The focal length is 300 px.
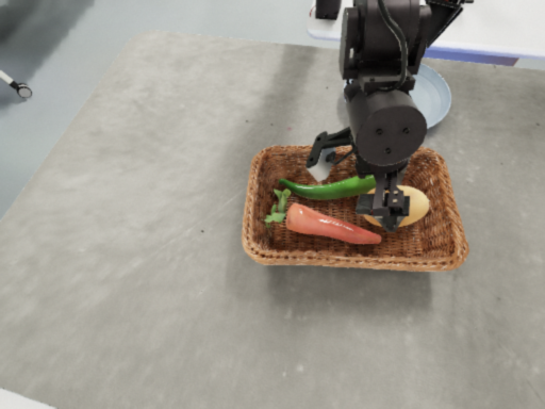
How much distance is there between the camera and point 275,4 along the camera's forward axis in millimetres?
2038

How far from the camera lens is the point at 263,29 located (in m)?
1.927

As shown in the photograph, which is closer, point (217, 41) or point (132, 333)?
point (132, 333)

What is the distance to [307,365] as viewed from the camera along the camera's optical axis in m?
0.398

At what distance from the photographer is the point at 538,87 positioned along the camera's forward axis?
0.583 metres

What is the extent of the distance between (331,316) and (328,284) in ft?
0.146

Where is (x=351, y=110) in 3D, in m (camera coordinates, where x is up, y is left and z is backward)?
(0.093, -0.079, -0.298)

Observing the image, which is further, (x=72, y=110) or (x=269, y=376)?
(x=72, y=110)

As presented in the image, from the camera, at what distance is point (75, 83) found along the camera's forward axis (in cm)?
182.0

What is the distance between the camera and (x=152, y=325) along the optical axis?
1.427 ft

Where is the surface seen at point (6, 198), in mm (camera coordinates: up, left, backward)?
(29, 1300, -1472)

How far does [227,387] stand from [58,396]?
0.751ft

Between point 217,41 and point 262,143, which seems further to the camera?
point 217,41

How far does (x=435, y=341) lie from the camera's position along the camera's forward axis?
0.400 metres

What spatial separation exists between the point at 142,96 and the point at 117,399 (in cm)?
55.9

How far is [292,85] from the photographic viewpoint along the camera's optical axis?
2.078 feet

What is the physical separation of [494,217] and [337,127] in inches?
11.72

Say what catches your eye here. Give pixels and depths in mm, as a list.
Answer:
- carrot [323, 226]: 432 mm
